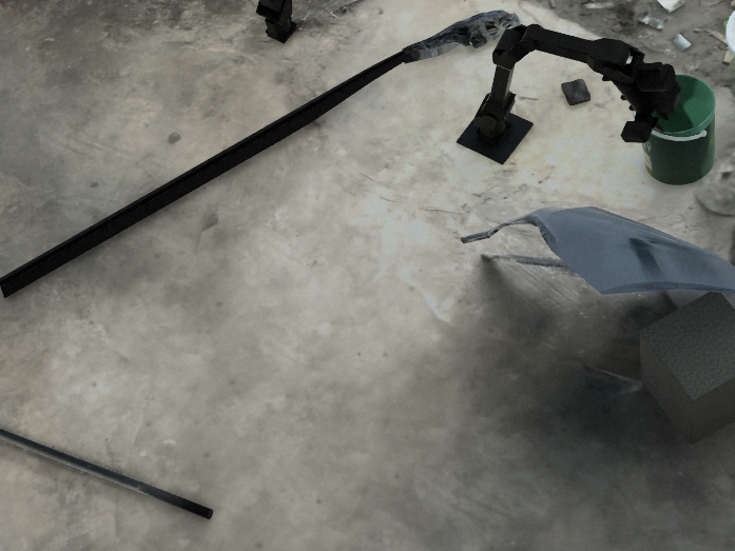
Query: For this image, determine the depth of the blue-grey panel @ (607,239).
[A] 4.8 m
[B] 2.8 m
Result: [B]
Query: I want to know how far the point at (679,175) is from the camera.
[A] 3.2 m
[B] 1.6 m
[C] 6.4 m
Result: [A]
Query: So how much further back is the point at (19,440) than the point at (703,280), then? No need to be exact.
Result: 0.4 m.
